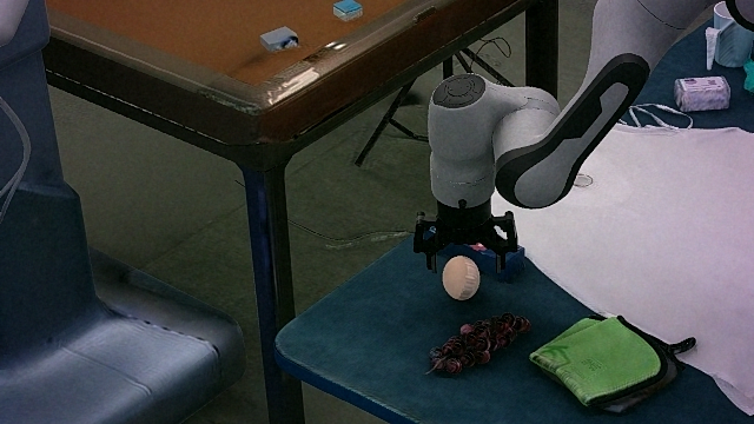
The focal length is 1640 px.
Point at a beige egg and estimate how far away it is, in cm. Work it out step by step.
Pixel: (467, 278)
Endpoints: (461, 255), (461, 300)
Size in the image = 300 - 255 = 45 px
True size ≈ 6.4 cm
Distance from the camera = focal length × true size / size in the image = 1640 × 6.4 / 45 = 233.2 cm
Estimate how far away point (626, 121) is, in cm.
279.6
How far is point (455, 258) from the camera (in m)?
2.37
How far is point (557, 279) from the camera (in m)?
2.42
